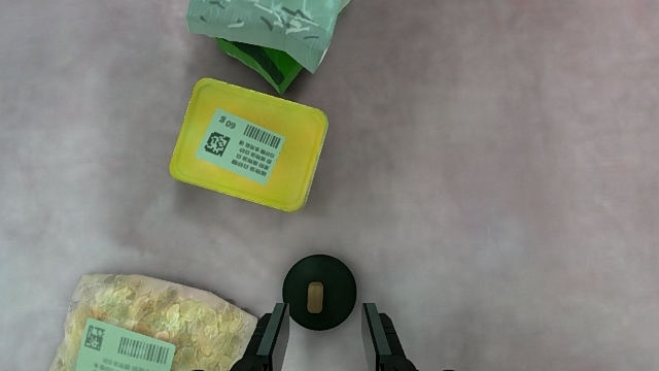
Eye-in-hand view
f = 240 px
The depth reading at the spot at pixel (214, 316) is 7 inches.
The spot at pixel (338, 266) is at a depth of 7 inches.
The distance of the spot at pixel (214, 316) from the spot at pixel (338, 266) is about 4 inches.
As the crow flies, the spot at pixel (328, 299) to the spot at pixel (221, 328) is 3 inches.
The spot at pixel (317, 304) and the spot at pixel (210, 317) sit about 3 inches from each other.
